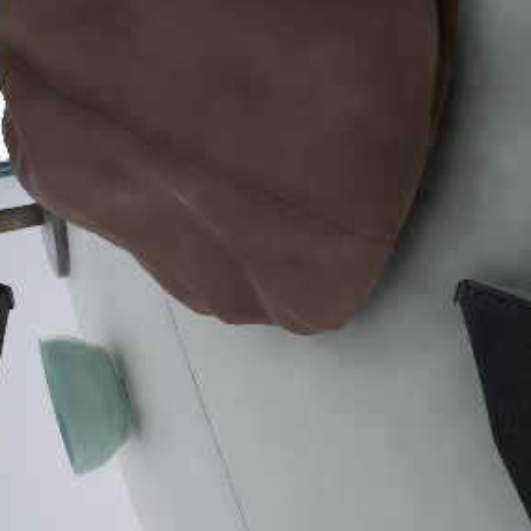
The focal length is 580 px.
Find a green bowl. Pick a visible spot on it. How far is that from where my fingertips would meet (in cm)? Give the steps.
Where the fingertips would meet: pixel (250, 291), depth ≈ 10.2 cm
Green bowl: pixel (95, 392), depth ≈ 45.1 cm
Ahead = object depth − fingertip depth = 45.1 − 10.2 = 34.9 cm
Right of the fingertips ≈ -8.6 cm
Down from the fingertips ≈ 10.7 cm
Total distance = √(ahead² + right² + down²) = √(34.9² + (-8.6)² + 10.7²) = 37.5 cm
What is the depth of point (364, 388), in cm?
15.4
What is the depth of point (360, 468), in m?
0.163
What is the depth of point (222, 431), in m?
0.275
